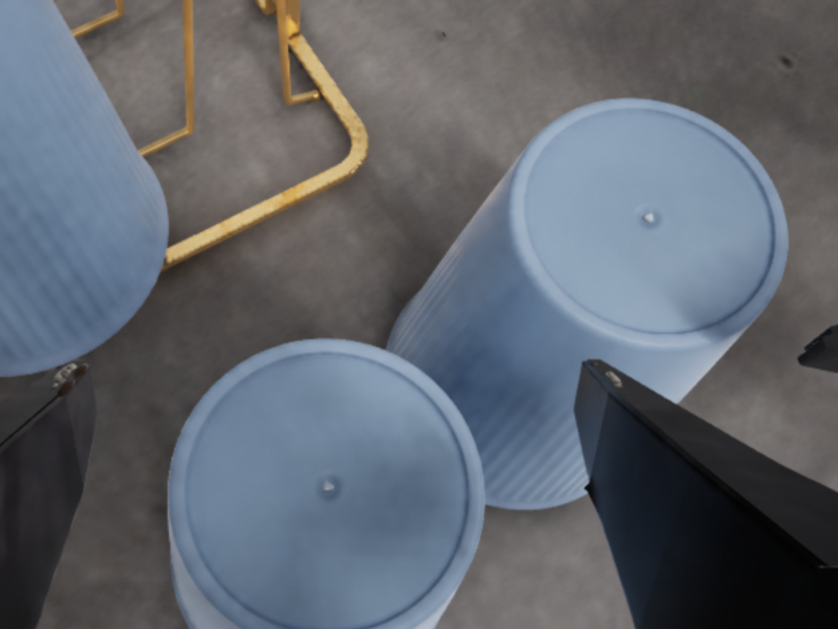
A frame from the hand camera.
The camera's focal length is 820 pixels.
Would a 10 cm advance of the TCP along its approach vector fall short of the gold wire cup holder at (291, 31)?
Answer:
Yes.
Compare the point at (327, 441) and the point at (751, 244): which is nearer the fingertips?
Answer:
The point at (327, 441).
Tell me whether the gold wire cup holder at (291, 31) sits left of the fingers.
Answer:
Yes.
